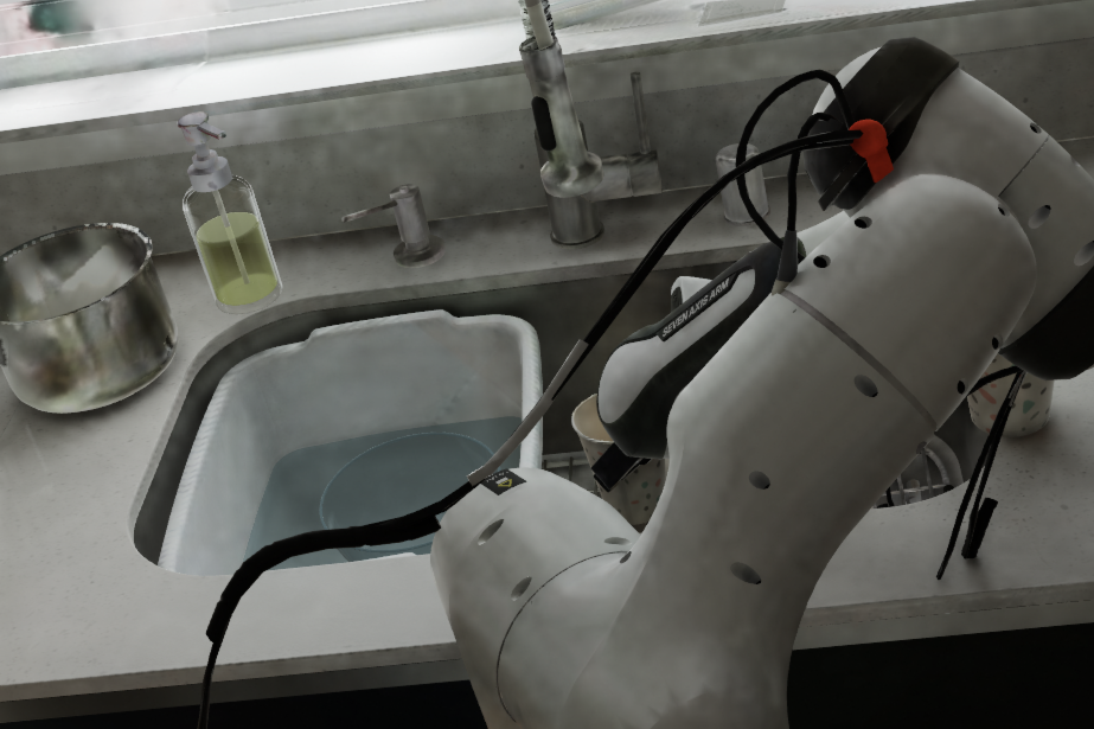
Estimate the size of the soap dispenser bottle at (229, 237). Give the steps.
Physical size ~ 12.6 cm
Opposite edges: (215, 191), (252, 311)
Apparent size = sqrt((252 - 215)**2 + (311 - 191)**2) = 126 px
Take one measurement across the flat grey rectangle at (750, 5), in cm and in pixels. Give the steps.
Physical size ~ 8.1 cm
Opposite edges: (701, 14), (785, 0)
Apparent size = sqrt((785 - 701)**2 + (14 - 0)**2) = 85 px
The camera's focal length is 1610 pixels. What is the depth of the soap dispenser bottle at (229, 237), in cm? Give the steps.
Depth = focal length * physical size / apparent size = 1610 * 12.6 / 126 = 161.0 cm
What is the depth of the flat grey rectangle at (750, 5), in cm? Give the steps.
Depth = focal length * physical size / apparent size = 1610 * 8.1 / 85 = 153.4 cm
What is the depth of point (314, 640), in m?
1.16
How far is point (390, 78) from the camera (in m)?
1.54
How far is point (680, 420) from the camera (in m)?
0.79
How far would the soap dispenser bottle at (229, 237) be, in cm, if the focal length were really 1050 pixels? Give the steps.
Depth = focal length * physical size / apparent size = 1050 * 12.6 / 126 = 105.0 cm
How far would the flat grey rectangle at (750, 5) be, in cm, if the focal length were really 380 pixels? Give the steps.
Depth = focal length * physical size / apparent size = 380 * 8.1 / 85 = 36.2 cm
